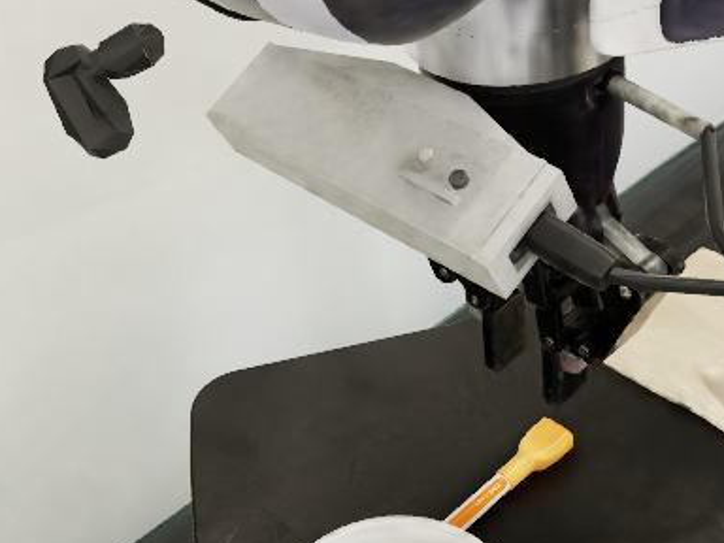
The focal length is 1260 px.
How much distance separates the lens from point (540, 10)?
1.329 ft

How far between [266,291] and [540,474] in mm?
1076

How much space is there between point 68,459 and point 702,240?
1189mm

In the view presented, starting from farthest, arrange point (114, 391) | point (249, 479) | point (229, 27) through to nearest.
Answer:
point (114, 391)
point (229, 27)
point (249, 479)

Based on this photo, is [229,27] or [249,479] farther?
[229,27]

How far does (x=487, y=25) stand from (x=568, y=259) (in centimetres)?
8.9

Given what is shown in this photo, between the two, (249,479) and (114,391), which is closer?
(249,479)

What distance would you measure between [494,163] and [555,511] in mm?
252

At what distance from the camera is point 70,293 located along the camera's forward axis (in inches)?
56.29

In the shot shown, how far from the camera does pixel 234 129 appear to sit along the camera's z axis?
1.438 ft

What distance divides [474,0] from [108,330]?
1.216m

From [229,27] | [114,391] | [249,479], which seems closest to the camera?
[249,479]

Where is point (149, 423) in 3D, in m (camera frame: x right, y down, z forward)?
(-0.275, 0.196, 1.615)

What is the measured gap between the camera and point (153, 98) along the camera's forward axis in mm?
1391

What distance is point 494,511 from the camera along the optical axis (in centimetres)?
58.9

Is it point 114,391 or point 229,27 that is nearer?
point 229,27

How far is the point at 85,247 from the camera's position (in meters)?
1.416

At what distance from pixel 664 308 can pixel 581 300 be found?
0.527 feet

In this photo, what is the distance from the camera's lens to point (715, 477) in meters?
0.589

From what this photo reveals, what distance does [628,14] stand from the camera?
41.3 centimetres

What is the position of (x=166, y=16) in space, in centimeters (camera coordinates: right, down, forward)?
(-20.7, -27.0, 135.5)

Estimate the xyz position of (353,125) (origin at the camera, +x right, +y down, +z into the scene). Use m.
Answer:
(-0.003, -0.048, 0.417)

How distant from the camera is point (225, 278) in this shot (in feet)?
5.221
